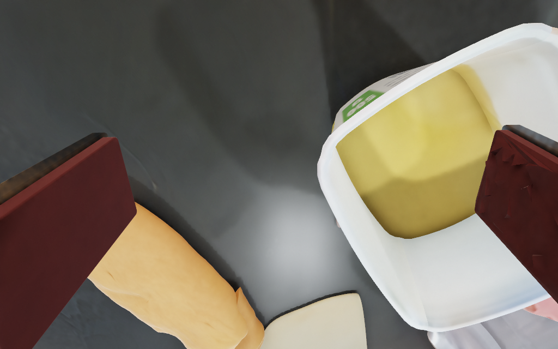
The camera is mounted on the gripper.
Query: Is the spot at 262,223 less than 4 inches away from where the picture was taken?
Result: No
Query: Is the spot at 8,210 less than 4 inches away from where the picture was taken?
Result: Yes
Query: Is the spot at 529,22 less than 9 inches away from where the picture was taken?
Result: Yes
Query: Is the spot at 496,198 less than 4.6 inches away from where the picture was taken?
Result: Yes
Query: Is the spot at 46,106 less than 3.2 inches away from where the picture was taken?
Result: No
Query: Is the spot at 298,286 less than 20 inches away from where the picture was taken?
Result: Yes
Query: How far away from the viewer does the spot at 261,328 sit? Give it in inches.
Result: 10.3 inches
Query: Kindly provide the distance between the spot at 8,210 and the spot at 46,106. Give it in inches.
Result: 7.2 inches
